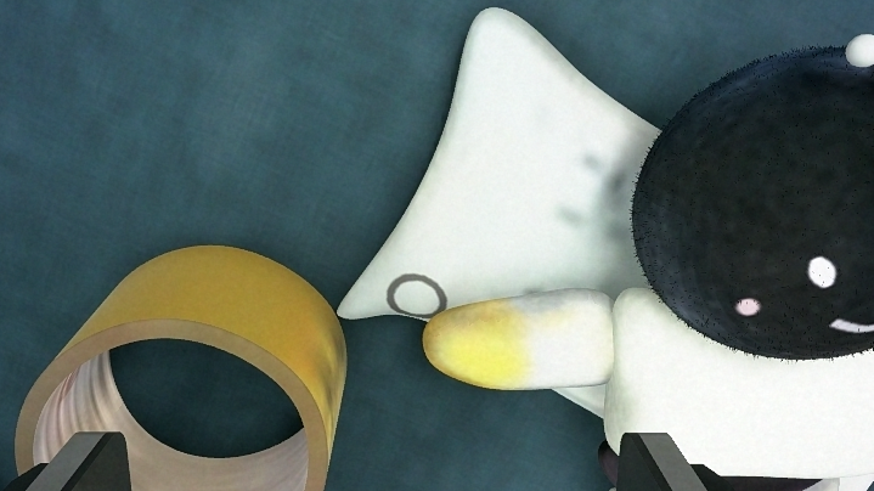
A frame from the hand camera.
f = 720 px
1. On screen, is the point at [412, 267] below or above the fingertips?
In the image, the point at [412, 267] is above the fingertips.
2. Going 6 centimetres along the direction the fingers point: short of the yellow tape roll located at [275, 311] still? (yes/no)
yes
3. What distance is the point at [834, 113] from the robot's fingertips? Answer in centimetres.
Around 11.7 centimetres to the point at [834, 113].
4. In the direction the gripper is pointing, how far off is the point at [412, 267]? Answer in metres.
0.102 metres ahead.
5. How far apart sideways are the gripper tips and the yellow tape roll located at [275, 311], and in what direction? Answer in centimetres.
I'd say 3.3 centimetres left.
